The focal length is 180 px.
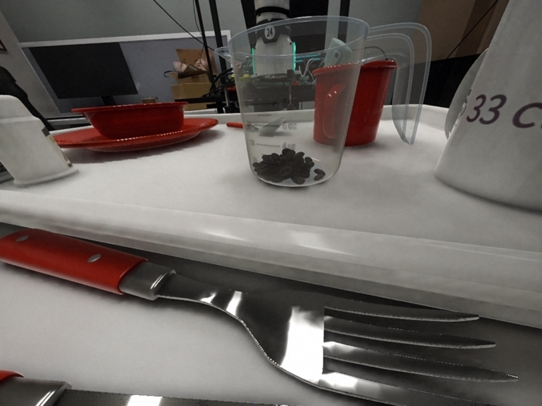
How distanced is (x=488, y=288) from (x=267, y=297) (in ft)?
0.177

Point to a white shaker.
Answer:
[20,144]

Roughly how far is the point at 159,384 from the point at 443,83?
2.016 meters

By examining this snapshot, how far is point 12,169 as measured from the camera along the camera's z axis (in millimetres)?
155

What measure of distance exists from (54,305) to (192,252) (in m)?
0.053

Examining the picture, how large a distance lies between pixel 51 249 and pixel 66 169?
0.510 feet

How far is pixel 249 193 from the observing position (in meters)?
0.125

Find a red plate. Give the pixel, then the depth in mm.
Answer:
[195,127], 383 mm

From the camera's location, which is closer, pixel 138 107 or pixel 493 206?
pixel 493 206

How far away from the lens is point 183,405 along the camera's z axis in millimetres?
40

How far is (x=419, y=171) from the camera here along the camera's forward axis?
0.465 feet

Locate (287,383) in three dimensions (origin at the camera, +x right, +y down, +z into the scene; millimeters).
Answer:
(4, 47, 46)

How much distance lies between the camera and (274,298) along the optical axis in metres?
0.061

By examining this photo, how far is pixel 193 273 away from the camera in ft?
0.252

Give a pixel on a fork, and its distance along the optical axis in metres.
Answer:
[297, 342], 0.051 metres

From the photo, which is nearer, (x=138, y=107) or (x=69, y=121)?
(x=138, y=107)

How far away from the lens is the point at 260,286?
0.070 m

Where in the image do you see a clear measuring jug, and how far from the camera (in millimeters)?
(275, 83), 90 millimeters

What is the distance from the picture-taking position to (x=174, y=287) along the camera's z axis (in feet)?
0.210

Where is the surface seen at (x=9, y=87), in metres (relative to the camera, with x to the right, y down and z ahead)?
(-1.477, -0.653, 0.996)

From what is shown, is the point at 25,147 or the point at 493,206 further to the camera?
the point at 25,147
